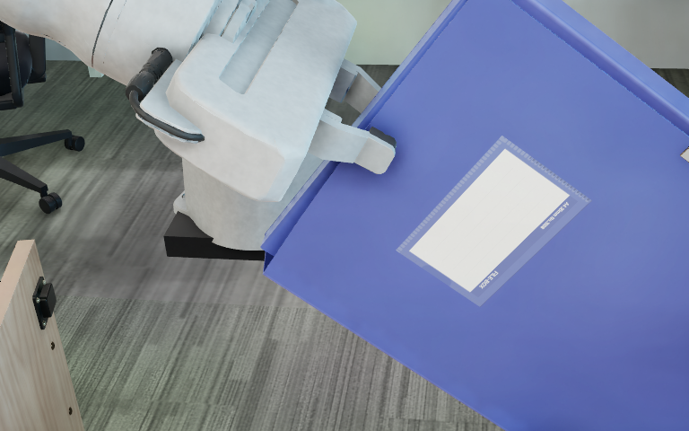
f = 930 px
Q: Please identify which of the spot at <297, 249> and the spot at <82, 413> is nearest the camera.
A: the spot at <297, 249>
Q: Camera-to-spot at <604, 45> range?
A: around 0.484 m
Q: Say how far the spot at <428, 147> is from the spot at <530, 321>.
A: around 0.133 m
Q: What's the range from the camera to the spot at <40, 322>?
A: around 0.970 m
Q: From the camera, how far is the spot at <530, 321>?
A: around 0.566 m
